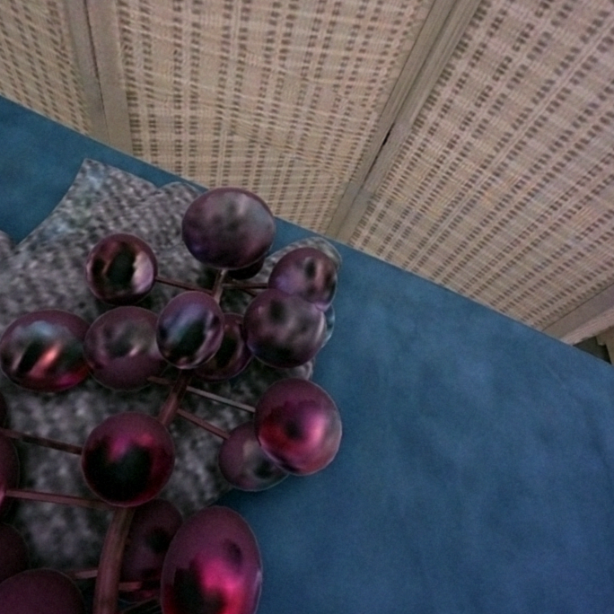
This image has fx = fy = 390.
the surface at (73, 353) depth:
87 millimeters
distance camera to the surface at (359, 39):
578 millimeters
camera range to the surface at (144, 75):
528 millimeters
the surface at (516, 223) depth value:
746 millimeters
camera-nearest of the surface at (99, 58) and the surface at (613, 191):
the surface at (99, 58)
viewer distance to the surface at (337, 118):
690 millimeters
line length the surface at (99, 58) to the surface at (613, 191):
787 millimeters
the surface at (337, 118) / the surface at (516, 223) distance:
394 millimeters
